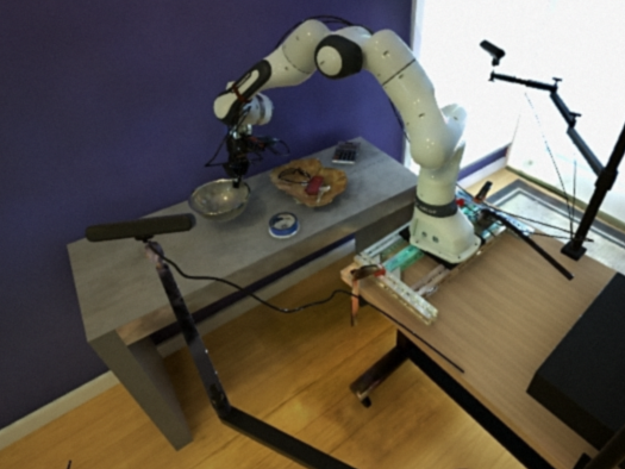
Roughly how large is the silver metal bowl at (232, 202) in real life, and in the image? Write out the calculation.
Physical size: about 19.8 cm
Opposite edges: (188, 199), (247, 199)
Size in the image = 247 - 188 = 59 px
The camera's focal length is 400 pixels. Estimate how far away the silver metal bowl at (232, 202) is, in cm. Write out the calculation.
Distance = focal length * physical size / size in the image = 400 * 19.8 / 59 = 134.2 cm
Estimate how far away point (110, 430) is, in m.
1.57
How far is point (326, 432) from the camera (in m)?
1.56
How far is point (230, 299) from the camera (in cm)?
191.8
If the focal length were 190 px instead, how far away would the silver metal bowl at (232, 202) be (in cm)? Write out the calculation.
Distance = focal length * physical size / size in the image = 190 * 19.8 / 59 = 63.8 cm
